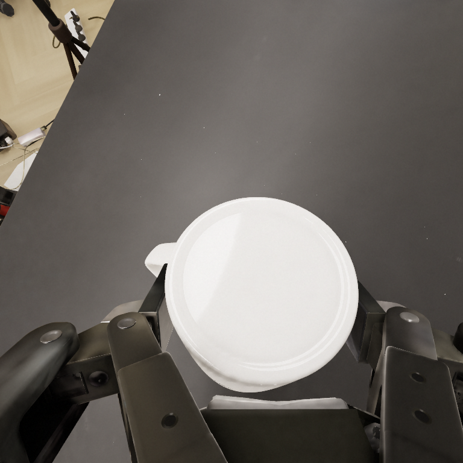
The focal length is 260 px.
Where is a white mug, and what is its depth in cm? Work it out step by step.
Position in the image: (243, 258)
Opposite edges: (218, 205), (304, 377)
Apparent size = sqrt((304 - 218)^2 + (377 - 205)^2) = 192 px
Actual size: about 6.7 cm
Distance from the camera = focal length * actual size / apparent size = 260 * 6.7 / 192 = 9.1 cm
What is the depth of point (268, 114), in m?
0.30
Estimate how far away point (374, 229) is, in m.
0.26
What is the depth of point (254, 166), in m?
0.29
